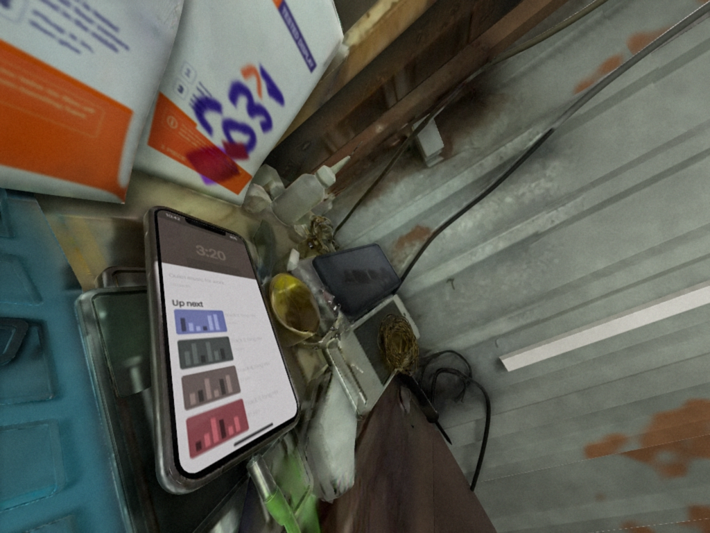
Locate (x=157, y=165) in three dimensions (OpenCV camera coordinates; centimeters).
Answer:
(-13.0, -6.6, 13.9)

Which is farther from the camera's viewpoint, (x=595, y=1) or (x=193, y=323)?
(x=595, y=1)

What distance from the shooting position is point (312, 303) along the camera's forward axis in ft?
0.66

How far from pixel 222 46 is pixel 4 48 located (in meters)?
0.09

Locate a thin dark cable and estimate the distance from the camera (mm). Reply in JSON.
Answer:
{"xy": [446, 100], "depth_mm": 257}

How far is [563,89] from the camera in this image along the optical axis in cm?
28.6

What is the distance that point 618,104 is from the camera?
0.27 m

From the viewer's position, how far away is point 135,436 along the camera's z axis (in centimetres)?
7.5

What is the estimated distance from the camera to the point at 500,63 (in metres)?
0.29

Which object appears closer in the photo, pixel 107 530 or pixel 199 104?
pixel 107 530

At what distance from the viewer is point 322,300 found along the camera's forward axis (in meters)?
0.23

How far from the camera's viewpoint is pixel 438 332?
1.180ft

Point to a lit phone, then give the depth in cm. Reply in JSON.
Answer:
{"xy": [202, 302], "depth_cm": 10.8}

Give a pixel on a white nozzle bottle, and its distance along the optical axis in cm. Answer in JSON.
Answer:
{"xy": [302, 194], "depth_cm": 25.0}

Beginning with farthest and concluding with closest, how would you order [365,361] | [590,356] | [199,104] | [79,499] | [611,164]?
[590,356]
[611,164]
[365,361]
[199,104]
[79,499]

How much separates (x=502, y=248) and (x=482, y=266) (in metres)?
0.04

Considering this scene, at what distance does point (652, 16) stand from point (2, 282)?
61.9cm

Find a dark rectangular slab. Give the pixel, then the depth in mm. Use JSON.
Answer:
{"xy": [365, 282], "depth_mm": 281}

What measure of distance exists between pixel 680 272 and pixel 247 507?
51.0 centimetres

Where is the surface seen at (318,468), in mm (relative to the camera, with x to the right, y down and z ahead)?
(-24, 130, 136)

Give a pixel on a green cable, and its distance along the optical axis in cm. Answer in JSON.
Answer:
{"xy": [283, 515], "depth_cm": 8.7}

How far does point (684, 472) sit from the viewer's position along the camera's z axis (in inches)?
11.81
